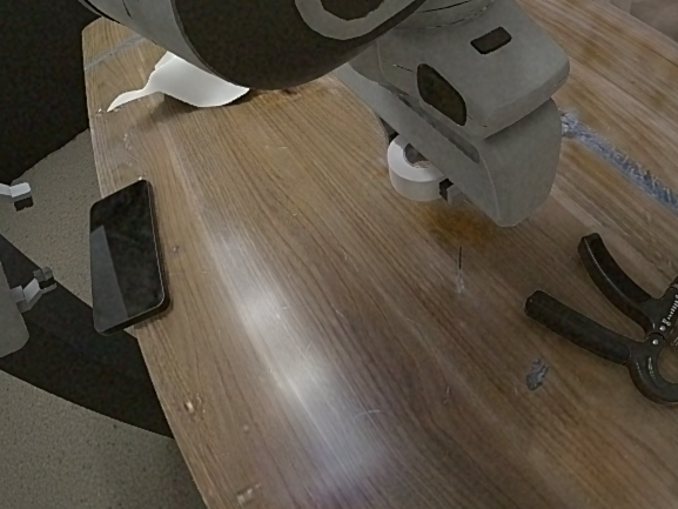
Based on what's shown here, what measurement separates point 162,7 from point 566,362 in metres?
0.326

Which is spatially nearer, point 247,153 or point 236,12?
point 236,12

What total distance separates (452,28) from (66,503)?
1.627 meters

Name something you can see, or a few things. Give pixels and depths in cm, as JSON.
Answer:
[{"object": "black hand grip exerciser", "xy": [625, 353], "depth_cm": 27.0}, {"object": "black phone", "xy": [121, 240], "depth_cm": 42.9}]

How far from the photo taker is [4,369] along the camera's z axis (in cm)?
62.0

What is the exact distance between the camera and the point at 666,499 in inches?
8.98

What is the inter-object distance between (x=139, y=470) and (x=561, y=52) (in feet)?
4.686

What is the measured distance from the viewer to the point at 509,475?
0.888 ft

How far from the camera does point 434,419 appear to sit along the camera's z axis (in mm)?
303

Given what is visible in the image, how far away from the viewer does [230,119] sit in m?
0.505

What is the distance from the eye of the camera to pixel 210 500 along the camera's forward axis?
0.301m

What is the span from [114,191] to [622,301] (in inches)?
20.63

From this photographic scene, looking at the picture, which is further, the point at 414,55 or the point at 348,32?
the point at 414,55

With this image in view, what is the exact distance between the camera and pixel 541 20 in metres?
0.498

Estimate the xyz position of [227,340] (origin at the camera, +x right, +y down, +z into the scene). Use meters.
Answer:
(-0.093, 0.072, 0.366)

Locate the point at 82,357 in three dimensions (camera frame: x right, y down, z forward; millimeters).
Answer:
(-454, 197, 709)

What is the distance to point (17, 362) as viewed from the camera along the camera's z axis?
62.6 centimetres
